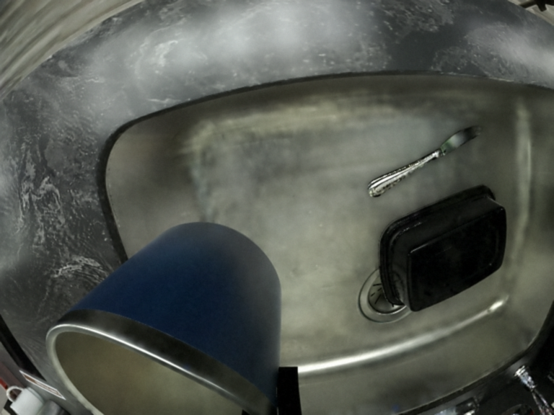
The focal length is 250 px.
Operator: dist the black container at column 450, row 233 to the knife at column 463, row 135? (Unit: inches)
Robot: 5.4
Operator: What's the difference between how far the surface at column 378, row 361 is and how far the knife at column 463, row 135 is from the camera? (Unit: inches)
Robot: 3.0
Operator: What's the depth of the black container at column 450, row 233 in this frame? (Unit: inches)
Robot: 9.8
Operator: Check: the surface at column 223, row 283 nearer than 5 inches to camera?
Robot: yep
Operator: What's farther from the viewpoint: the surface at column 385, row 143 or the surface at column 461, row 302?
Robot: surface at column 461, row 302
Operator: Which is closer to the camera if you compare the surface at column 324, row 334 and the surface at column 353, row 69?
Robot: surface at column 353, row 69
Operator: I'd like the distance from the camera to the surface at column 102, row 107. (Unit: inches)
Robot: 4.8
